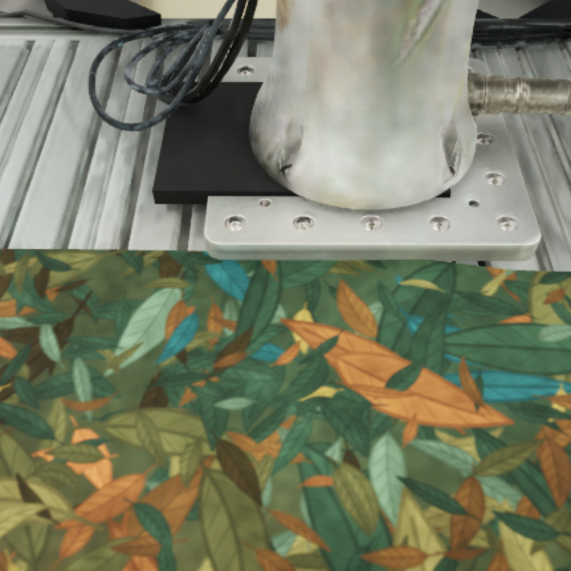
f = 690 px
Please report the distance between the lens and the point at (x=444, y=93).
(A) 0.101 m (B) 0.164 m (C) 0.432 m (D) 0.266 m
C
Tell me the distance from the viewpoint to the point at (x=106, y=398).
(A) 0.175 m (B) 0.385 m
B
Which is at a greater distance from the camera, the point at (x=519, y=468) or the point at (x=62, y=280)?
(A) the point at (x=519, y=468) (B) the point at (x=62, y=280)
B
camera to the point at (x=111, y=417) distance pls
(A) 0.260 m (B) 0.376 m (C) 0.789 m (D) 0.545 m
B
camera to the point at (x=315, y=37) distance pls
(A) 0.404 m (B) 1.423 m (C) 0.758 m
A
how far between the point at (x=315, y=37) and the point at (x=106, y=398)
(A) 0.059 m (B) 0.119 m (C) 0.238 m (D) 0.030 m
C
